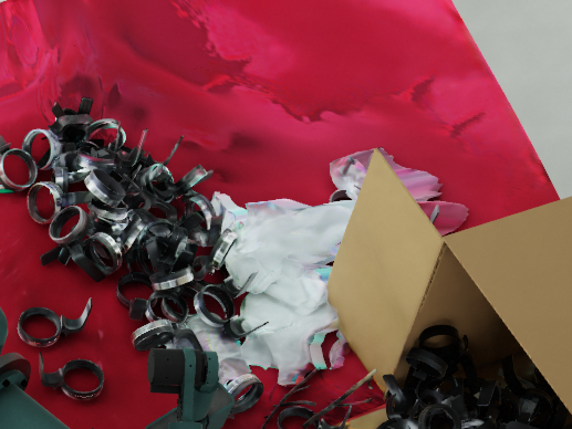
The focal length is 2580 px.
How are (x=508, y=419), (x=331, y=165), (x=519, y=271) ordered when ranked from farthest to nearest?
(x=331, y=165), (x=508, y=419), (x=519, y=271)

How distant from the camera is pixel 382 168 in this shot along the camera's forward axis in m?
4.127

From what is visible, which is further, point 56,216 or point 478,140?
point 478,140

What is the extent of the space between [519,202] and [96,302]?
0.839 metres

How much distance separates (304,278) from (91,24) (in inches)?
27.96

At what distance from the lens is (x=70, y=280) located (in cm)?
435.7

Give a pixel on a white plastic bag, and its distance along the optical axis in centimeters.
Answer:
[290, 339], 432.9 centimeters

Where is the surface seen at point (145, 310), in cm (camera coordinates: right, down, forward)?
(-23.5, 16.0, 430.8)

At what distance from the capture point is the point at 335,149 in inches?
184.44

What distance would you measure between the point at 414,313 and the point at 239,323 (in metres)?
0.342

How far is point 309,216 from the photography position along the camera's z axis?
4.482 m

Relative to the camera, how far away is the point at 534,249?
403.4 cm

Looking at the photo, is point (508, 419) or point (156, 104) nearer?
point (508, 419)

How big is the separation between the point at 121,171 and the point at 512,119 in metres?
0.811

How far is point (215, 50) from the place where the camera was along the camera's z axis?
15.728 feet

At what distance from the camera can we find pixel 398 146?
472.2 centimetres

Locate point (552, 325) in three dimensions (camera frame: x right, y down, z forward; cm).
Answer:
(40.8, 17.0, 393.5)

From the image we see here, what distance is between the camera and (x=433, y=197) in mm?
4654
